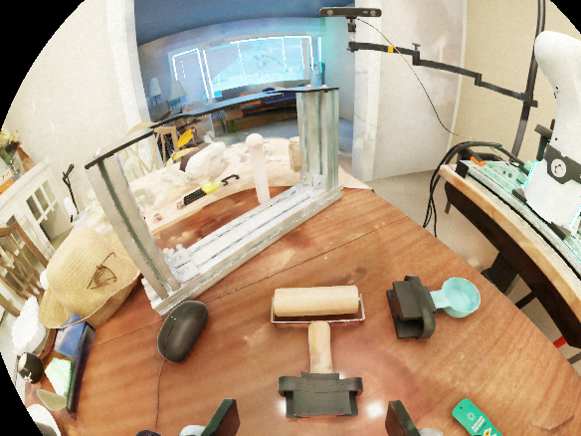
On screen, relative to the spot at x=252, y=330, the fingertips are lower.
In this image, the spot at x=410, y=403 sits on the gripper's right.
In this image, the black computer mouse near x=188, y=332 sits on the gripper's left.
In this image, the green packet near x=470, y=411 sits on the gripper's right.
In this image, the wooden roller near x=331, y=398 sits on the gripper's right.
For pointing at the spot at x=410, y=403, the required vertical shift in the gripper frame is down.
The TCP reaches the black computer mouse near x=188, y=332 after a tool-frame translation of 0.178 m to the left, 0.023 m down and 0.156 m forward.
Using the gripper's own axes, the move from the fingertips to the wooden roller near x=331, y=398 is 0.018 m to the right, 0.058 m down and 0.083 m forward.
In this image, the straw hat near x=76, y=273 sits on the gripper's left.
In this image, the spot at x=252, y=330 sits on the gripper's left.
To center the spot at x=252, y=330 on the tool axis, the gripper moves 0.091 m to the left and 0.022 m down.
